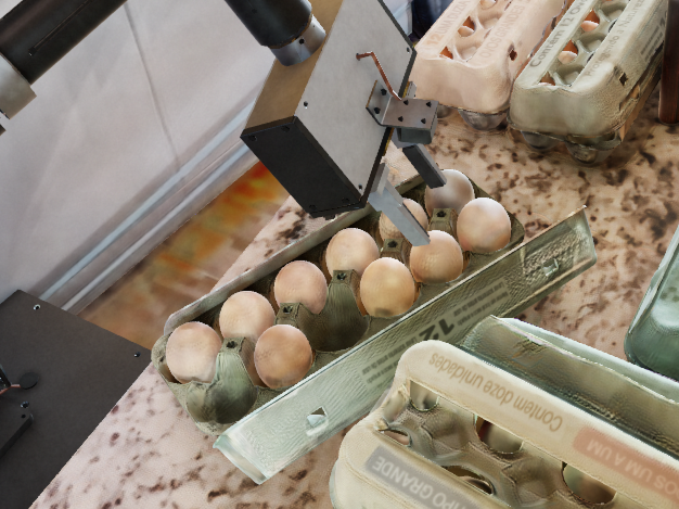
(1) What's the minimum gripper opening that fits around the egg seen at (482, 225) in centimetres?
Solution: Roughly 4.3cm.
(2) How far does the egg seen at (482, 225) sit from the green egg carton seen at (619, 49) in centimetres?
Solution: Approximately 21.4cm.
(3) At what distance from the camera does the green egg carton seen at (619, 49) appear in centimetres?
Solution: Estimated at 90.4cm.
